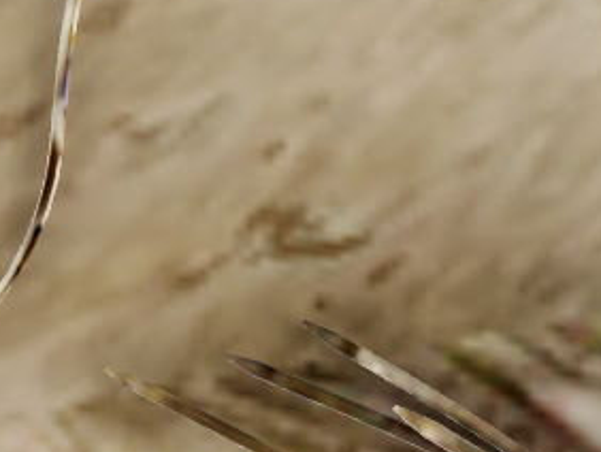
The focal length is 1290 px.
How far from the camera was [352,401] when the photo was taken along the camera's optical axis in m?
0.184

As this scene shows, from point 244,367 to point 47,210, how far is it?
0.038 m

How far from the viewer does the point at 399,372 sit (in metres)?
0.187

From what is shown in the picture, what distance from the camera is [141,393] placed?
0.186 meters

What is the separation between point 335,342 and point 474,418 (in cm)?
2.3

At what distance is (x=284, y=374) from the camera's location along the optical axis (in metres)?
0.184

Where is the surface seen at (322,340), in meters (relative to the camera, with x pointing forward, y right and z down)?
(0.188, 0.003, 0.017)

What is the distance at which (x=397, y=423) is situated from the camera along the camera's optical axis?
0.600 feet

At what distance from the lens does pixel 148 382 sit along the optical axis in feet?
0.612

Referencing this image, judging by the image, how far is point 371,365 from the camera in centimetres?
18.7

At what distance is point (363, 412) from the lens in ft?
0.600

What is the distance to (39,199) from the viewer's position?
0.627 feet

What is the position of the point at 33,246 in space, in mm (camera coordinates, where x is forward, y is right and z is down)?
(190, -40, 3)

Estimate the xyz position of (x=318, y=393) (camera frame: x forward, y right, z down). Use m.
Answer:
(0.183, 0.003, 0.024)
